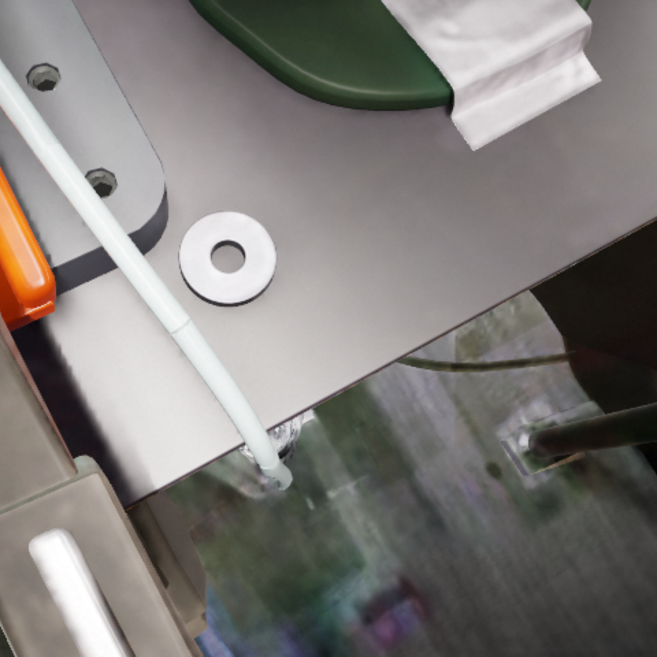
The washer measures 2.0 cm across.
